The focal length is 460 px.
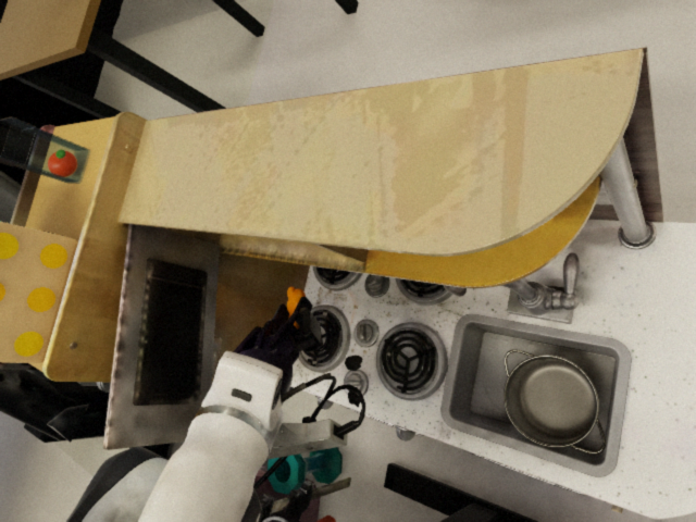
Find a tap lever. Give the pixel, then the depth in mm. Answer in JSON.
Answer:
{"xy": [570, 283], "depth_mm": 643}

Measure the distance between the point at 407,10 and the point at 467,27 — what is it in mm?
293

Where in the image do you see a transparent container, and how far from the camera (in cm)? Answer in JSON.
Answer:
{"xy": [23, 146], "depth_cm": 64.2}

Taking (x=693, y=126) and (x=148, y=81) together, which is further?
(x=148, y=81)

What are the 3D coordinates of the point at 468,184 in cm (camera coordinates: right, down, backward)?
(9.3, -5.9, -35.9)

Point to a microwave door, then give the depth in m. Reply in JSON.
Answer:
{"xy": [164, 301], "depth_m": 0.684}

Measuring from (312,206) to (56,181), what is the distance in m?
0.557

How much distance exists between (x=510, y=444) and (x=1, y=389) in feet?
6.775

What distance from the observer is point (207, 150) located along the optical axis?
572 mm

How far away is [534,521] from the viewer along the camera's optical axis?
1.130 meters

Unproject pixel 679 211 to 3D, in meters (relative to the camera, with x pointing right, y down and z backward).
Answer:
(0.796, -0.119, -1.117)

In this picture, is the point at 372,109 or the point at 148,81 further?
the point at 148,81

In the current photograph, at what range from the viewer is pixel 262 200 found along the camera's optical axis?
49.3cm

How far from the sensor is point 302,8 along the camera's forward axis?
6.957 ft

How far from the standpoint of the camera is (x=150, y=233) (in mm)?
685

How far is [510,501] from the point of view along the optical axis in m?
1.189

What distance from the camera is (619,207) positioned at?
0.529 meters

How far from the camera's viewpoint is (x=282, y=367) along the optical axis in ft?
1.778

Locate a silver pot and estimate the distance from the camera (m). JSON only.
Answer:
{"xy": [552, 410], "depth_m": 0.729}

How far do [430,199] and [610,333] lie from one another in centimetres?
43.4

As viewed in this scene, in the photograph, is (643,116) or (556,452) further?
(556,452)
